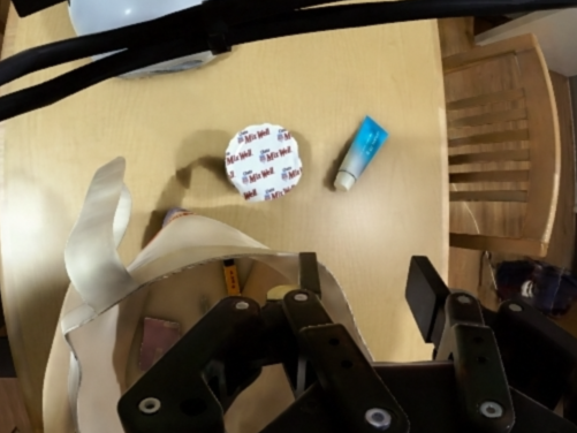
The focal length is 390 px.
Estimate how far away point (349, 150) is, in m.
0.590
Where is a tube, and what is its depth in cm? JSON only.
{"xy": [364, 143], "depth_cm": 59.0}
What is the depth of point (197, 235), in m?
0.339
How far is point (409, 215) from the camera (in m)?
0.658
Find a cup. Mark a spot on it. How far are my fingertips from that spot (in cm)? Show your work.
Where the fingertips would meet: at (361, 272), depth ~ 17.2 cm
Cup: at (249, 157), depth ~ 46.6 cm
Ahead = object depth - fingertip depth = 46.6 - 17.2 = 29.4 cm
Right of the fingertips ~ -9.2 cm
Down from the fingertips ~ -11.5 cm
Total distance = sqrt(ahead**2 + right**2 + down**2) = sqrt(29.4**2 + (-9.2)**2 + (-11.5)**2) = 32.9 cm
